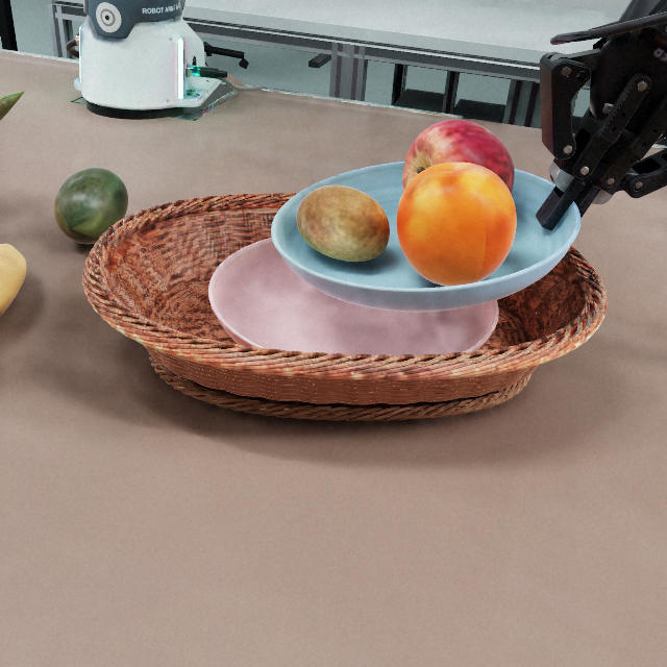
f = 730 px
(1) What's the camera's distance to the brown wicker basket at <169, 269>? Tell me briefly.
Solution: Depth: 552 millimeters.
(2) Between the orange fruit at <459, 233> and the green avocado at <94, 200>, which is at greater depth? Tell me briefly.
Solution: Probably the green avocado.
(3) The brown green kiwi at <360, 232> nearer to the lens than the surface at <118, 93>? Reply YES or NO.
Solution: YES
(4) How far away from the viewer does the surface at <5, 421> sit? Answer in a sentence.
Solution: That's 441 millimeters.
(5) In terms of distance to the camera, which is greater: the surface at <554, 141> or the surface at <173, 69>? Answer in a sentence.
Solution: The surface at <173, 69>, it's more distant.
(6) Does the gap between the lens and the surface at <660, 636> exceed 800 millimeters? Reply YES or NO.
Solution: NO
(7) Which of the surface at <274, 151> and the surface at <414, 597> is at the front, depth-wise? Answer in a sentence.
Solution: The nearer one is the surface at <414, 597>.
(8) Give the 3D distance separating the orange fruit at <459, 233> and the surface at <554, 141>. Tell me briefly.
Solution: About 95 millimeters.
